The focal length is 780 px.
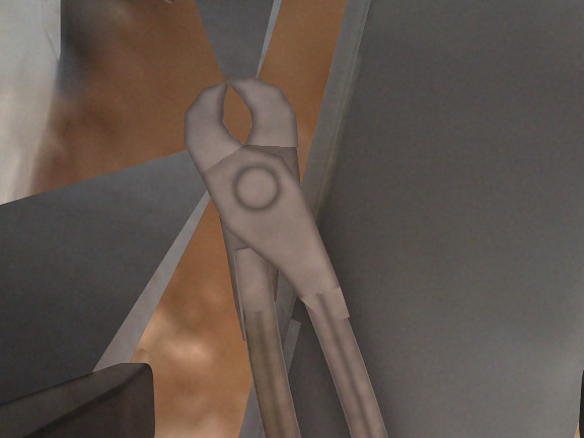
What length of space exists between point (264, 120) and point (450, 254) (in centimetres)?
6.5

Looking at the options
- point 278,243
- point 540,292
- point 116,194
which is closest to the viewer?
point 278,243

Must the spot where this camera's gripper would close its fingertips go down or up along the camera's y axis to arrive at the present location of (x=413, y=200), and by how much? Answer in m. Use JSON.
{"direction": "up", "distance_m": 0.030}

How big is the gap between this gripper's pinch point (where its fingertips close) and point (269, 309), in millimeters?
98

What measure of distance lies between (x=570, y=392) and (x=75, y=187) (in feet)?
2.551

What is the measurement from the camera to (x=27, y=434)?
6.8cm

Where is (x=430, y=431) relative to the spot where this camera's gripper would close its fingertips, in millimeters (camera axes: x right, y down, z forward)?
(29, 35, 117)

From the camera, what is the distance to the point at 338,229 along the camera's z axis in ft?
0.693

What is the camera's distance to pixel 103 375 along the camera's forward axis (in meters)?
0.092

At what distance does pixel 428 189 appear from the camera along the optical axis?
21.1cm

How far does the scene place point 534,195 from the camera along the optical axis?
213 mm

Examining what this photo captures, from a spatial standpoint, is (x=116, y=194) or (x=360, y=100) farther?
(x=116, y=194)

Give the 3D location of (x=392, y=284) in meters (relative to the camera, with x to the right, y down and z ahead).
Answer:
(0.028, 0.018, 0.214)

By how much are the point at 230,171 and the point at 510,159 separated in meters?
0.077

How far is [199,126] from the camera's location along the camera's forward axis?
18.9cm

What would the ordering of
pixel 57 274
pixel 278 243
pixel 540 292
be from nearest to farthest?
pixel 278 243 < pixel 540 292 < pixel 57 274

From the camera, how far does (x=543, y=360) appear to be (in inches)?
8.61

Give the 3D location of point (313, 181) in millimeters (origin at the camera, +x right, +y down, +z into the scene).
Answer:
(6, -11, 223)

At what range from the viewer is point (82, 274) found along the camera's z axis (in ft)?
1.765

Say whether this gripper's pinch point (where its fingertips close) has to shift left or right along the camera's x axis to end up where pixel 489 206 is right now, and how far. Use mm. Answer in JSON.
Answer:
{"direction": "right", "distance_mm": 44}

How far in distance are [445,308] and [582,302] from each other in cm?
3.9

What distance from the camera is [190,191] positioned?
139.0 cm

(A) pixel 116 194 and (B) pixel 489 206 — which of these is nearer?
(B) pixel 489 206

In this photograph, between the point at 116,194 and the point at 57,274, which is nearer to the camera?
the point at 57,274

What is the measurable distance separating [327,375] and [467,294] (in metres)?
0.045

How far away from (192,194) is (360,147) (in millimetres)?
1158

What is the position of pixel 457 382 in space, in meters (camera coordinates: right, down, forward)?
(0.046, 0.046, 0.218)
